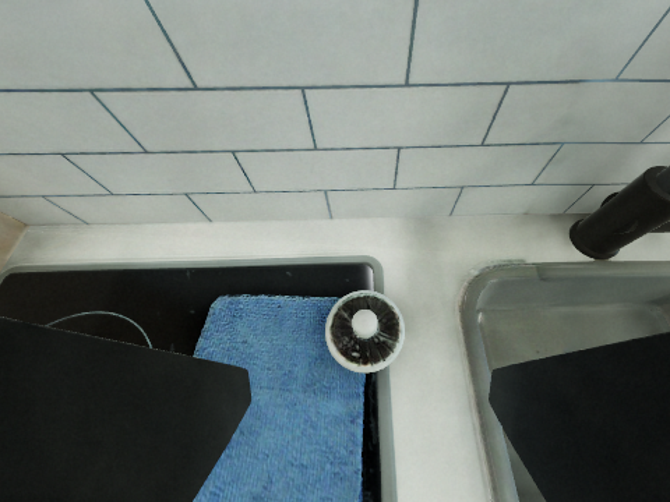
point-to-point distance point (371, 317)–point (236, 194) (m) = 0.135
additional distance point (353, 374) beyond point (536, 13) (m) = 0.065
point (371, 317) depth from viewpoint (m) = 0.136
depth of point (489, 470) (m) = 0.135
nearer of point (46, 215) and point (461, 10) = point (461, 10)
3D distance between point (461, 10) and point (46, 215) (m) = 0.310
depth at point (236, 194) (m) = 0.207
